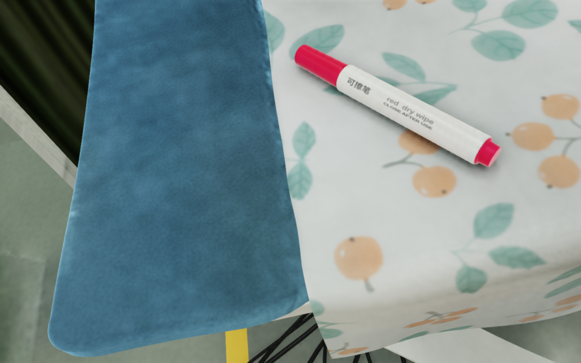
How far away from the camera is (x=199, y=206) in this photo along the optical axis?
28.2 cm

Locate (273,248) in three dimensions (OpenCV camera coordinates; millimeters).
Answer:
(-9, 36, 259)

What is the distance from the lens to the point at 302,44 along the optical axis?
34.0cm

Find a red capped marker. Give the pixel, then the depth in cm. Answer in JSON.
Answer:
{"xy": [448, 134], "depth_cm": 26.1}

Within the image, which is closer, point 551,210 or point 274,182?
point 551,210

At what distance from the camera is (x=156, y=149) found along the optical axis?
310mm

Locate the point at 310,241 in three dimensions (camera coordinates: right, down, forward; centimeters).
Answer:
(1.1, 3.1, 25.2)

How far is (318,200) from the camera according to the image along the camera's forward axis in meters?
0.269

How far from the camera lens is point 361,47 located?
1.082 ft

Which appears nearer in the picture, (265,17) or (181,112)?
(181,112)

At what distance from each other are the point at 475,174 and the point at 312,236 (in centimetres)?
9.5

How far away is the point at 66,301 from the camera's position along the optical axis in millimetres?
262

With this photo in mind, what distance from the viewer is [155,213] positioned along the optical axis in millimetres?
284

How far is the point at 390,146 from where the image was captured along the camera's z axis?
0.926ft

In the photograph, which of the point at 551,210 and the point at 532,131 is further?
the point at 532,131

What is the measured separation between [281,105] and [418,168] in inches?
3.81

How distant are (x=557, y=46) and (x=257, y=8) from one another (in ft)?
0.690
